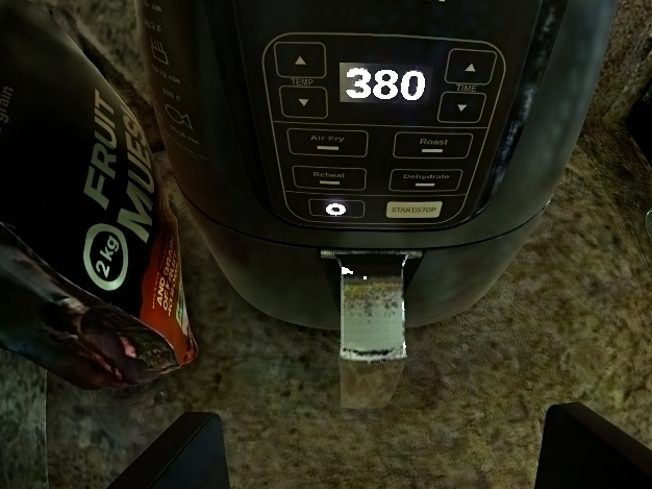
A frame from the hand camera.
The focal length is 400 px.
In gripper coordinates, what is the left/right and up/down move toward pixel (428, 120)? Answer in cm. 1.9 right, 8.1 up
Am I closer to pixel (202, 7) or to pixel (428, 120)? pixel (428, 120)
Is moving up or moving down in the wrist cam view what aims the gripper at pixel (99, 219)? up
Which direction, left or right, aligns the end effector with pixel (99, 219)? left
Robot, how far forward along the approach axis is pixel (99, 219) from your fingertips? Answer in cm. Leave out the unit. 14.2
